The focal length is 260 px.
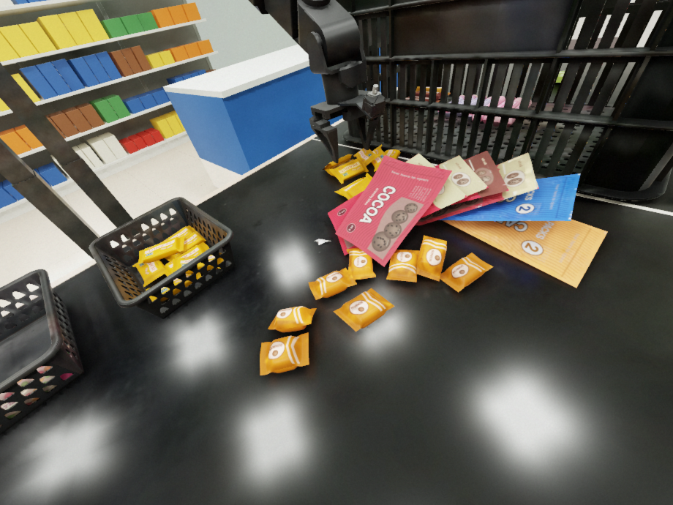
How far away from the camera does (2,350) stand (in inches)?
13.70

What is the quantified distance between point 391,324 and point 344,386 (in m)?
0.084

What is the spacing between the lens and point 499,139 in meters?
0.447

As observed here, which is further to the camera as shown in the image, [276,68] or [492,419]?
[276,68]

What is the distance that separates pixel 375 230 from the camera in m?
0.366

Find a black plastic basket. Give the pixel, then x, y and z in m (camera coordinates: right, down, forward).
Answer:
[53, 337], at (-0.304, 0.090, 0.275)

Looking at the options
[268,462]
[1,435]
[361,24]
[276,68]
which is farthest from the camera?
[276,68]

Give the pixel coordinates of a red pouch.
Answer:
[381,200]

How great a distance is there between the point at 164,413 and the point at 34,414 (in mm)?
158

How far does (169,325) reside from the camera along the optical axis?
0.344 metres

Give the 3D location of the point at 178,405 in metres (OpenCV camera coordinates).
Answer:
(-0.164, 0.157, 0.271)

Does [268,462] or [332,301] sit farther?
[332,301]

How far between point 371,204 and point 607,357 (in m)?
0.289

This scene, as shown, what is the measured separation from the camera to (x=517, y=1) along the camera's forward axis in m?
0.335

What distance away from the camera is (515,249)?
1.143 ft

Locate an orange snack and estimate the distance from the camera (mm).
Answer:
(399,270), 335 mm

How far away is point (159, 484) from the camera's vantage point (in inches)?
8.96

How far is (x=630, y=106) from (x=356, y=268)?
1.269 feet

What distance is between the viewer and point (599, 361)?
9.92 inches

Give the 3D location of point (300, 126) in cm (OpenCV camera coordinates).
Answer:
(-26.2, -88.7, 182.5)
